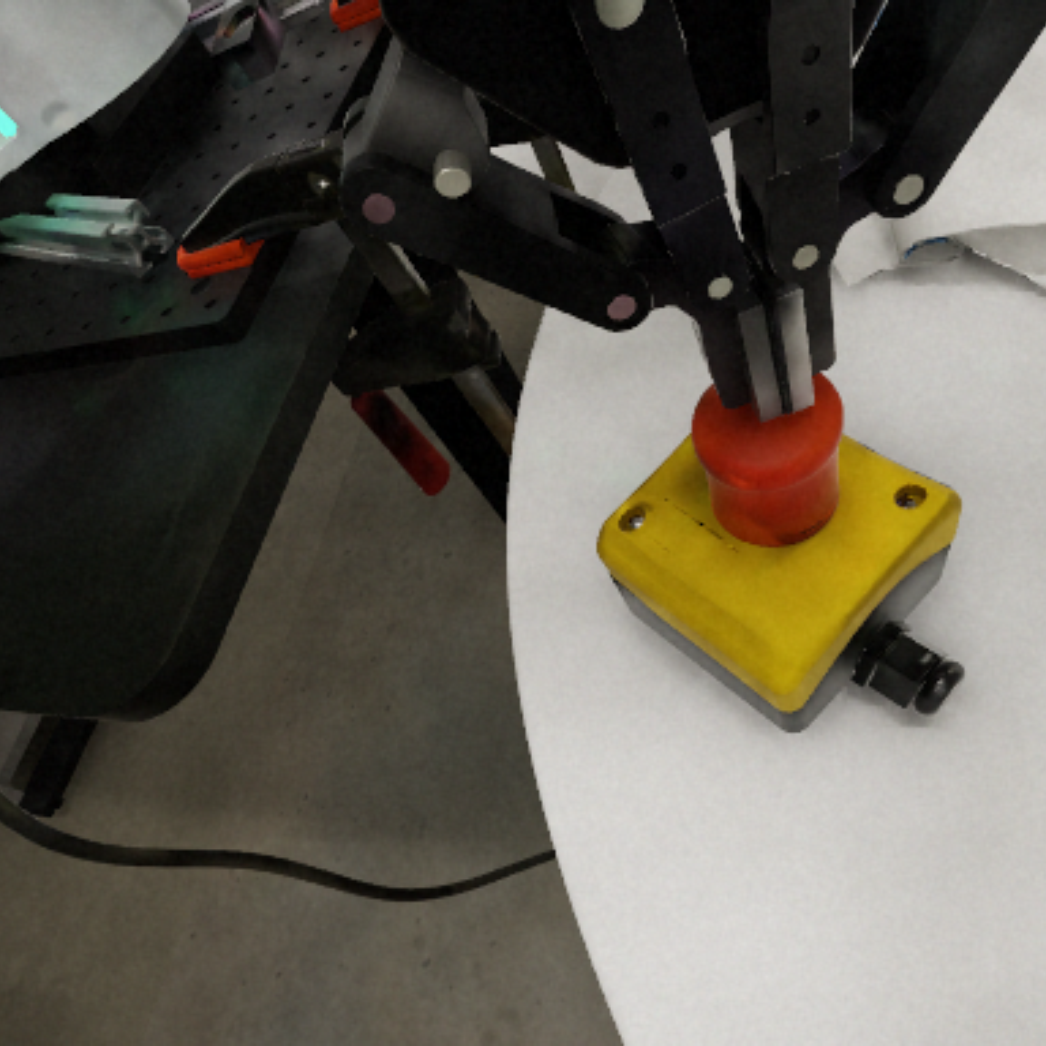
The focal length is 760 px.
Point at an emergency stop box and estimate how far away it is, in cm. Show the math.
Pixel: (783, 562)
Edge pixels: (673, 451), (963, 676)
Size in pixels = √((963 - 673)² + (676 - 451)²) = 367 px
Physical size ≈ 10.2 cm
Distance = focal length · physical size / size in pixels = 760 · 10.2 / 367 = 21.1 cm
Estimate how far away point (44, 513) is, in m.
0.30
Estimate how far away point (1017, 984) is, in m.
0.19
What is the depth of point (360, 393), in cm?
39.6
